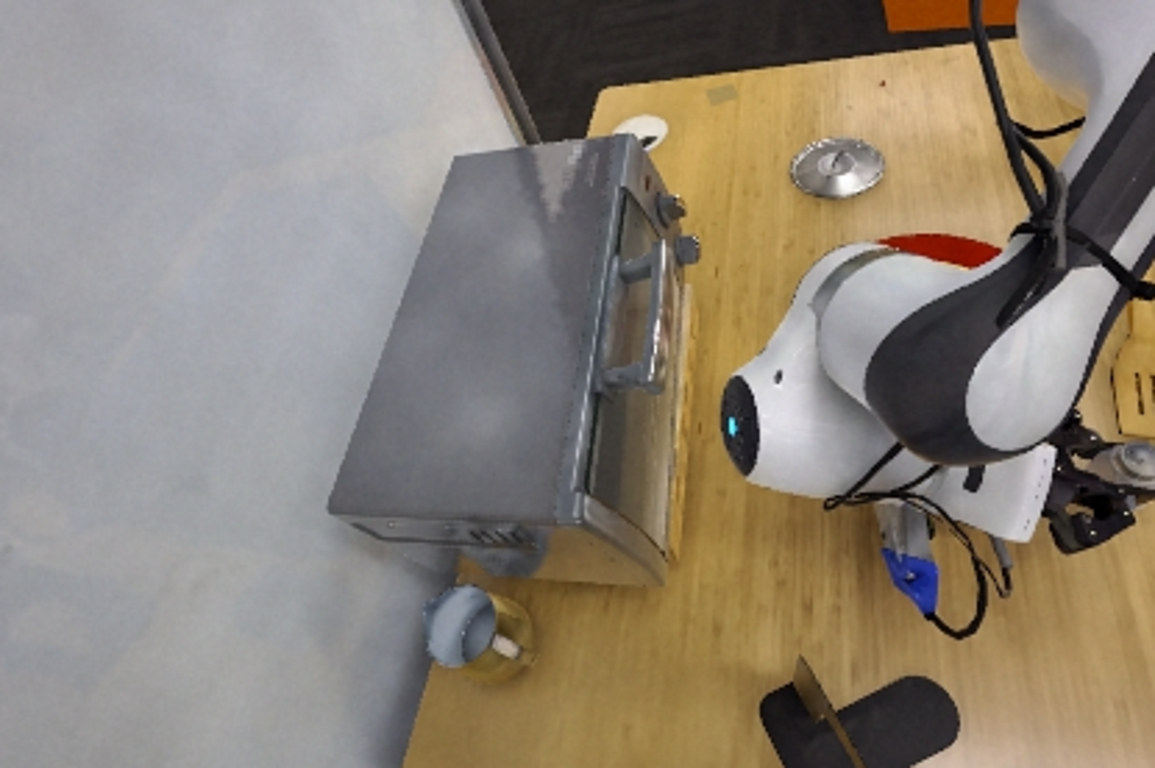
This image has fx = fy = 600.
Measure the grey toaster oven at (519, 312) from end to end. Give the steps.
Real span ~ 40.5 cm
Endpoints: (493, 575), (537, 145)
Apparent span = sqrt((537 - 493)**2 + (575 - 145)**2) = 432 px
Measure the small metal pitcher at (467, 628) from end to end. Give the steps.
Real span ~ 11.2 cm
Endpoints: (423, 607), (536, 660)
Apparent span = sqrt((536 - 423)**2 + (660 - 607)**2) = 125 px
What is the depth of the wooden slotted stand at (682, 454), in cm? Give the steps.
Real span ~ 30.3 cm
Endpoints: (676, 561), (692, 283)
Apparent span = sqrt((692 - 676)**2 + (561 - 283)**2) = 278 px
Distance = focal length * real span / apparent span = 600 * 30.3 / 278 = 65.4 cm
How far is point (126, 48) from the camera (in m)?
0.38
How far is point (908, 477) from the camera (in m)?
0.40
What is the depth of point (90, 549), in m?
0.35
